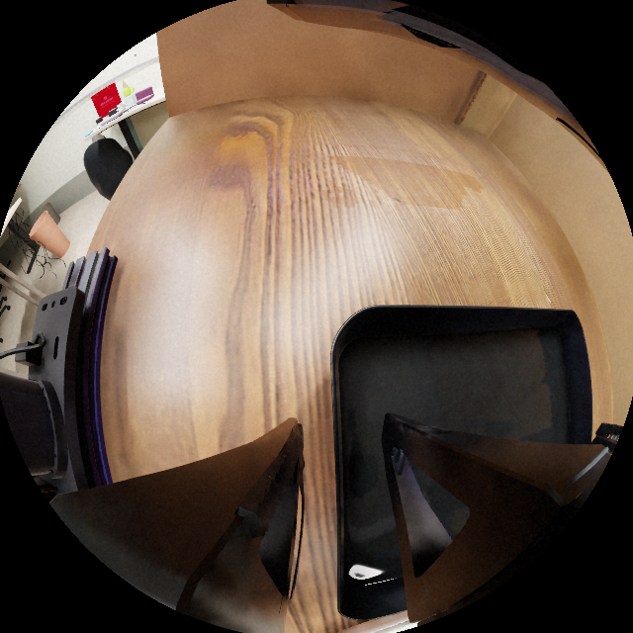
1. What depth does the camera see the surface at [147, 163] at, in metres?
0.196
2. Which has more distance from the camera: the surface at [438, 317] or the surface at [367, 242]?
surface at [367, 242]
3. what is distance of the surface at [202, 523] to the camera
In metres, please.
0.014
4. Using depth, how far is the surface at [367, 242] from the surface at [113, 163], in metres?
1.706
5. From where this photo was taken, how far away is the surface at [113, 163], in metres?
0.754
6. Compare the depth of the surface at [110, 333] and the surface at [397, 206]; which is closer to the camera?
surface at [110, 333]
